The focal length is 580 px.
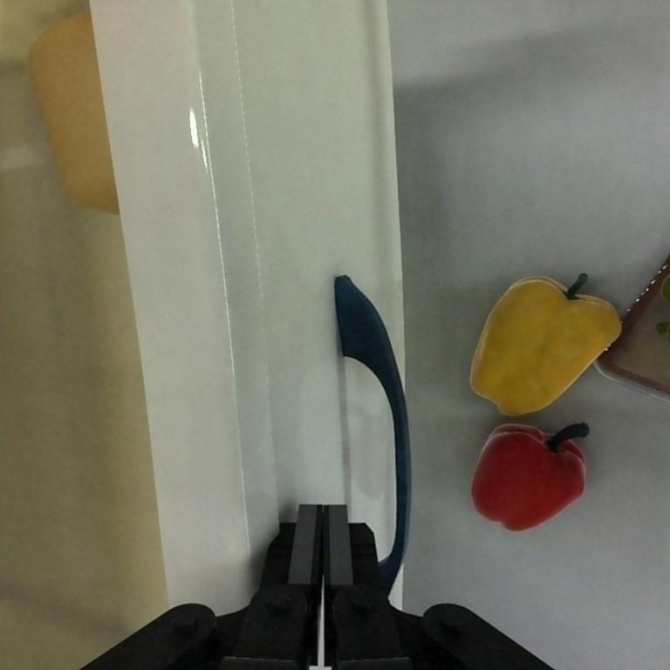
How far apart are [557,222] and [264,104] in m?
0.270

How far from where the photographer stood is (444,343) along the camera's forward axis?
41.3 centimetres

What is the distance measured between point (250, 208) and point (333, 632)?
9.4 centimetres

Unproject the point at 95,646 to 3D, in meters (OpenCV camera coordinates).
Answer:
(-0.149, 0.194, 0.360)

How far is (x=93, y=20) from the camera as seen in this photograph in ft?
0.403

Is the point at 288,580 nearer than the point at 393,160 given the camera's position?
Yes

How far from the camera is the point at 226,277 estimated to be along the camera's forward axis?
0.416 ft

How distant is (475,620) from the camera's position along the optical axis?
11.7 centimetres

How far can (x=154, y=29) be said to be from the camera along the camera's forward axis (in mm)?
117

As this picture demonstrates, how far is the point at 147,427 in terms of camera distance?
0.319 metres

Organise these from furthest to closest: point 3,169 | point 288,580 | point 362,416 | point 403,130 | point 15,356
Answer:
point 403,130 → point 15,356 → point 3,169 → point 362,416 → point 288,580

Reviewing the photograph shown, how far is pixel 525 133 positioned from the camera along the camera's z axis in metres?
0.360

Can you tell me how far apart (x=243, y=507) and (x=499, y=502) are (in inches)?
10.40

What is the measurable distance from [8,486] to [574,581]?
396mm

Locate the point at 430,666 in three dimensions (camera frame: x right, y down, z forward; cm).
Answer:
(1.9, 6.4, 11.3)

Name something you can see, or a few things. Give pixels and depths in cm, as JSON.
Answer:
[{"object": "red bell pepper", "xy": [554, 465], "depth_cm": 34.3}, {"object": "yellow bell pepper", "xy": [528, 327], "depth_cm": 32.7}]

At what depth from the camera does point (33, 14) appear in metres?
0.236

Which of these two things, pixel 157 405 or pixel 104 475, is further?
pixel 104 475
